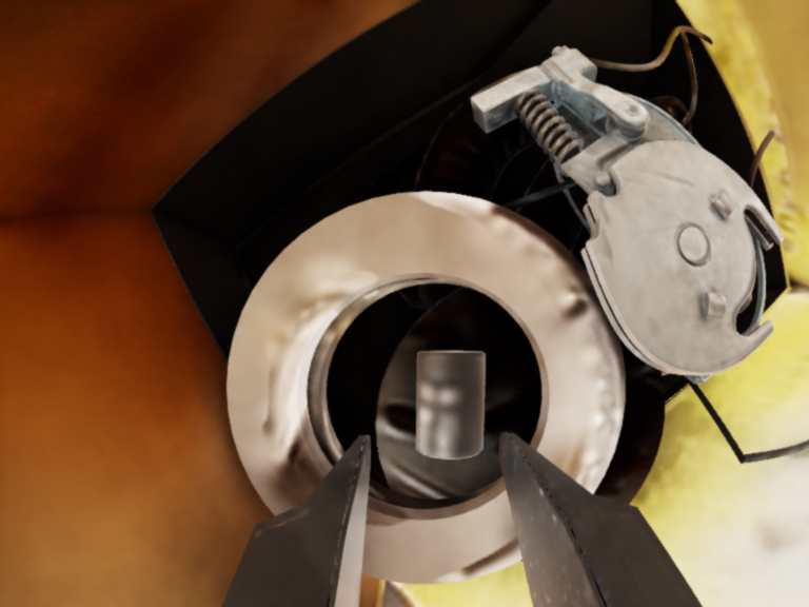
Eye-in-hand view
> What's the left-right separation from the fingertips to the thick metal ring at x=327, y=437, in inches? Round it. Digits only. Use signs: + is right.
-1
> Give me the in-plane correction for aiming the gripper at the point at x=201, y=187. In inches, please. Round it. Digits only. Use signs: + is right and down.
-3, -2
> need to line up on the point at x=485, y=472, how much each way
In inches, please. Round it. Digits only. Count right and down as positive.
+1, +1
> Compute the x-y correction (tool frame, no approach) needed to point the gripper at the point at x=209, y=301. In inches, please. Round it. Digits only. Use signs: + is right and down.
-3, -1
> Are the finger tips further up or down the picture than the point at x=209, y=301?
down
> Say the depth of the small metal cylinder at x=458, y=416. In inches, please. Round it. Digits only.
3
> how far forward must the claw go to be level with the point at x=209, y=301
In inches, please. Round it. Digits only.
2
